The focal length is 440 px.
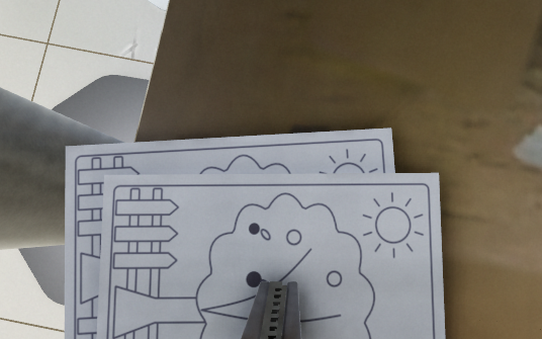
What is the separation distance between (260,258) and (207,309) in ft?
0.08

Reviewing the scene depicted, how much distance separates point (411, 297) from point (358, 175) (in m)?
0.05

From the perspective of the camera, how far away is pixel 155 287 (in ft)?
0.52

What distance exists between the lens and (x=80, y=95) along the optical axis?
1023 millimetres

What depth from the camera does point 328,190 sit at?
0.515 ft

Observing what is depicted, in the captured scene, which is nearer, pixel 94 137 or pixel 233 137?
pixel 233 137

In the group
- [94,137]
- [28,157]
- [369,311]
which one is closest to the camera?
[369,311]

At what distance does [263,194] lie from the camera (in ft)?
0.52

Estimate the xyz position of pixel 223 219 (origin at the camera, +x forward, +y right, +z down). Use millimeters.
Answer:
(159, -16, 18)

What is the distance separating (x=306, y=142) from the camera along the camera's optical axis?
0.532 feet

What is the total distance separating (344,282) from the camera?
0.15 meters

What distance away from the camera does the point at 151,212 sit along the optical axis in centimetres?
16.2

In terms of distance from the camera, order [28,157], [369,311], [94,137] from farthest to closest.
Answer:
[94,137]
[28,157]
[369,311]

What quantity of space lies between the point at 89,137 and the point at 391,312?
53.6 cm

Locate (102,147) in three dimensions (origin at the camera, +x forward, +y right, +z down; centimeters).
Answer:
(16.9, -6.1, -0.8)

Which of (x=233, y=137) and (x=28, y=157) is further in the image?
(x=28, y=157)

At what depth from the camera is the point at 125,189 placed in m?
0.16

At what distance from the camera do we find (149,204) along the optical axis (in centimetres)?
16.2

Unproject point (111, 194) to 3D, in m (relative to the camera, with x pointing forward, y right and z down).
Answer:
(0.164, -0.056, 0.009)

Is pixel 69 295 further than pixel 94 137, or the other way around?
pixel 94 137

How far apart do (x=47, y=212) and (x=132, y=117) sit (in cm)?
53.3

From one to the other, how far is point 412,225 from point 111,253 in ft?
0.35

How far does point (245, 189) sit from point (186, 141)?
2.9 cm
